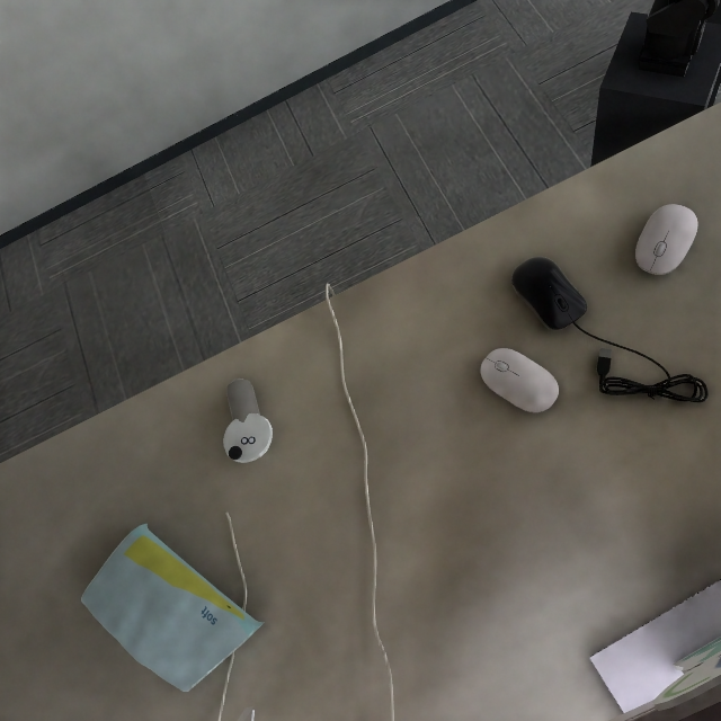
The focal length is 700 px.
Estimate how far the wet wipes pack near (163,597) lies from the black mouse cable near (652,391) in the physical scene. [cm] 60.4
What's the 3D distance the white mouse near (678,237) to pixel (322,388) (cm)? 47.7
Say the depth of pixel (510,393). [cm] 83.3
